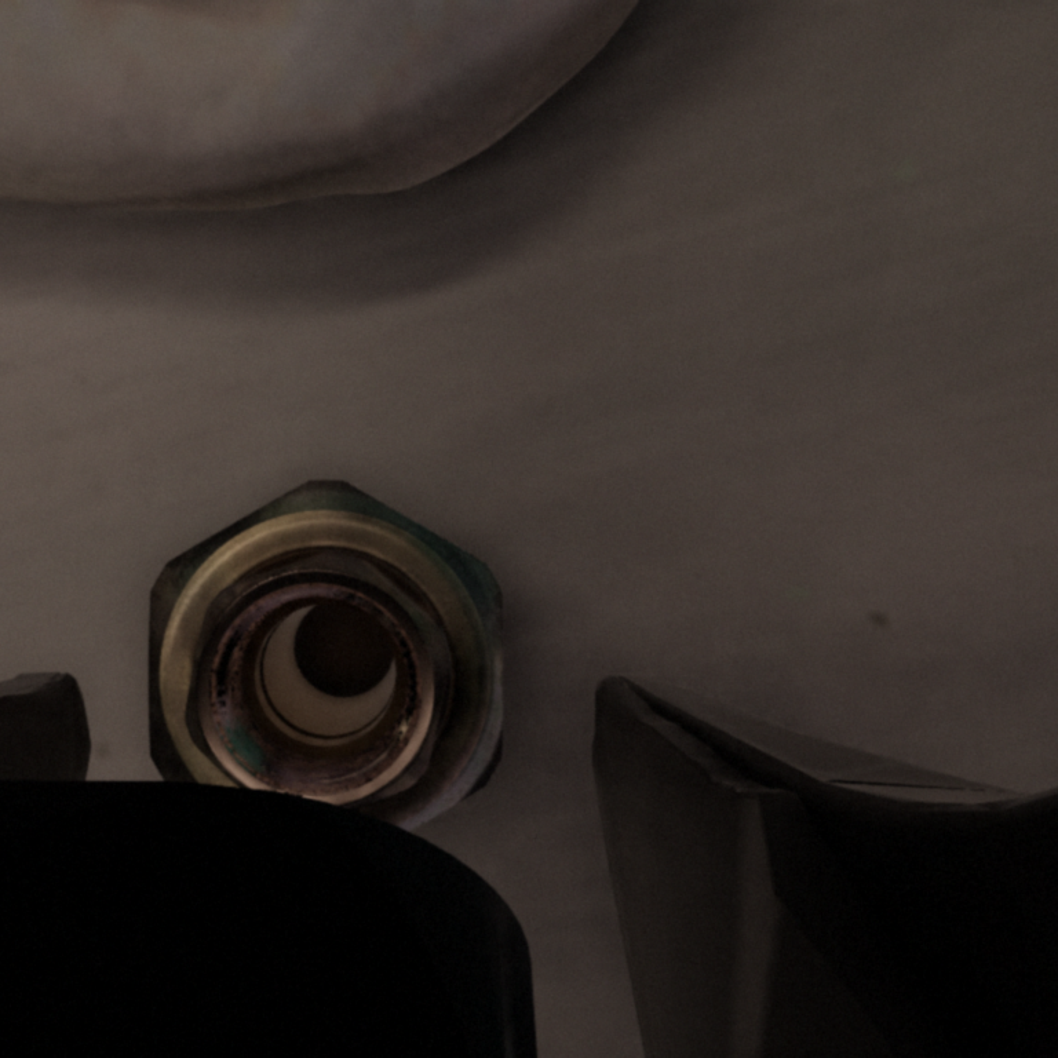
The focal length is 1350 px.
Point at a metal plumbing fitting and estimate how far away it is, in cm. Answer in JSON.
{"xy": [233, 606], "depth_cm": 13.7}
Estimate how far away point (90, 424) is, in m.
0.189
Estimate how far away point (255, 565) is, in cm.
14.9
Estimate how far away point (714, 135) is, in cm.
18.8
